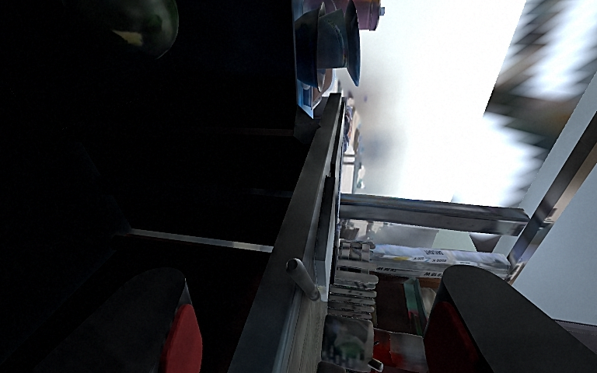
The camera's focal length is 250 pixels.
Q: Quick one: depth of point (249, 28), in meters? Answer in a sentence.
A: It's 0.529 m away.
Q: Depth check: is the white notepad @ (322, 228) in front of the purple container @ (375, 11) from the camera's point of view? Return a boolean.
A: True
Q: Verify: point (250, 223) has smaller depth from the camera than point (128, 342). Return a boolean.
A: False
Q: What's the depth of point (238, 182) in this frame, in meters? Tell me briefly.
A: Looks like 0.775 m.
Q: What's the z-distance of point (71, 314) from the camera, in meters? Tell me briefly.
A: About 0.765 m from the camera.
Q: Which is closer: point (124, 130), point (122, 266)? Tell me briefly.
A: Closer: point (124, 130)
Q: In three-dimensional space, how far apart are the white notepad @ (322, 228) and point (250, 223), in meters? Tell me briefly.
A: Looks like 0.652 m.
